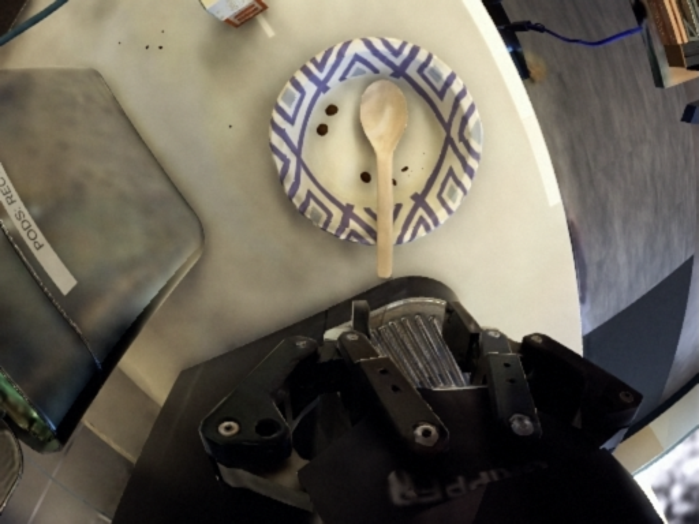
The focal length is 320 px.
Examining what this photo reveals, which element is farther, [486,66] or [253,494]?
[486,66]

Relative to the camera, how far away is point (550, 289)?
29.8 centimetres

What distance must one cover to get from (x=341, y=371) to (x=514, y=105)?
0.801 ft

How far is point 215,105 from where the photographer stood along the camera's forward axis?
221mm

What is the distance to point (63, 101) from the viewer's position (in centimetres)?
14.8

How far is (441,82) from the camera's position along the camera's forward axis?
0.612 feet

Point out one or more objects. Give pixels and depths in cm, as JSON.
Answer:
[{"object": "spoon", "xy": [385, 96], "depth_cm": 21.6}, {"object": "blue patterned paper bowl", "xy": [318, 195], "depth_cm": 23.7}]

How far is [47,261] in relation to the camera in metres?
0.11

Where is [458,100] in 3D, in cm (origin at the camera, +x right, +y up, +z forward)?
(7.4, 11.1, 18.9)

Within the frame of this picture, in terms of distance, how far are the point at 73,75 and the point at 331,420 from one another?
1.148 feet

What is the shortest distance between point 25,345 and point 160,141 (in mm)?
207

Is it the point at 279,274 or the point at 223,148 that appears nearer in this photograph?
the point at 223,148

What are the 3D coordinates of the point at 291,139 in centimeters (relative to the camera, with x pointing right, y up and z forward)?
(-4.1, 8.7, 21.2)

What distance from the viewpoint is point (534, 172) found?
0.797 feet

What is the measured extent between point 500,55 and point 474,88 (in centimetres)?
3.9

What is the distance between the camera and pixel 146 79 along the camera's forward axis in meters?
0.21

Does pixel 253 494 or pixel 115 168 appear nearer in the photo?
pixel 253 494

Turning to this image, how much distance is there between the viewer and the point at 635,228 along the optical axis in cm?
115.8
